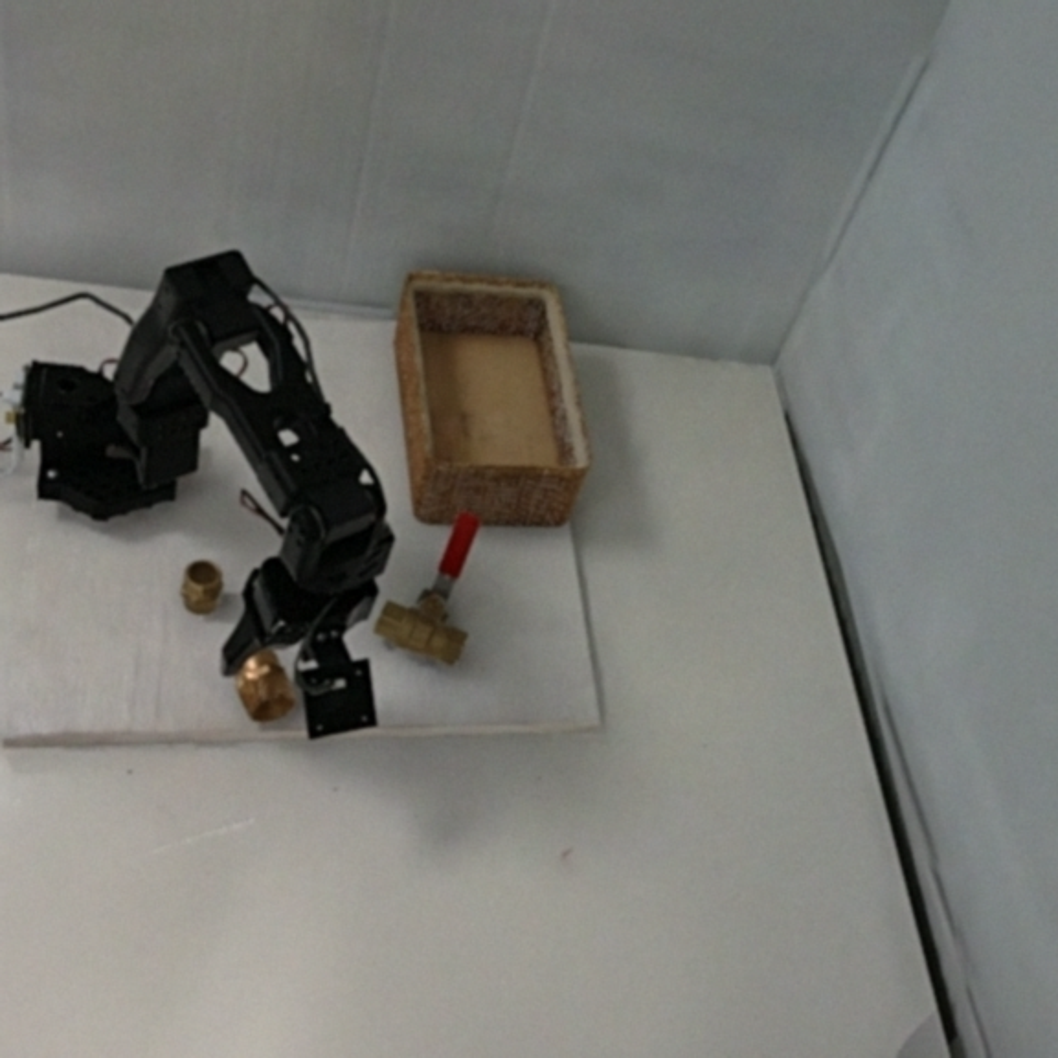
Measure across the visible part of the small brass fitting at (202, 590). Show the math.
Real size ~ 3.7 cm
Opposite edges: (202, 560), (202, 615)
Apparent size = 615 - 560 = 55 px
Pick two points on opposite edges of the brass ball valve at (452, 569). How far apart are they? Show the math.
Real size ~ 10.2 cm
Opposite edges: (411, 651), (478, 518)
Apparent size = sqrt((478 - 411)**2 + (651 - 518)**2) = 149 px
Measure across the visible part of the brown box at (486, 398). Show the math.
Real size ~ 13.8 cm
Opposite edges: (400, 408), (578, 389)
Apparent size = sqrt((578 - 400)**2 + (408 - 389)**2) = 179 px
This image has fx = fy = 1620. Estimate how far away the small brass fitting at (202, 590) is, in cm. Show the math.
Depth = focal length * real size / apparent size = 1620 * 3.7 / 55 = 109.0 cm
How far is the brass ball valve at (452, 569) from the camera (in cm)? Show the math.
Depth = focal length * real size / apparent size = 1620 * 10.2 / 149 = 110.9 cm
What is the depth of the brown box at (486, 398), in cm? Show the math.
Depth = focal length * real size / apparent size = 1620 * 13.8 / 179 = 124.9 cm
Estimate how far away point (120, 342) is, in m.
1.227
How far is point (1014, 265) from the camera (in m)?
1.069
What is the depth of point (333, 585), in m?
0.934
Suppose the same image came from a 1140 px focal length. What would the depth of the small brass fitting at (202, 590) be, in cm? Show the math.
Depth = focal length * real size / apparent size = 1140 * 3.7 / 55 = 76.7 cm
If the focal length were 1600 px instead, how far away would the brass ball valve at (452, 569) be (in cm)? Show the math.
Depth = focal length * real size / apparent size = 1600 * 10.2 / 149 = 109.5 cm
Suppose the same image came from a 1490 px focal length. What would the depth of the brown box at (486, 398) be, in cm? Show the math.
Depth = focal length * real size / apparent size = 1490 * 13.8 / 179 = 114.9 cm
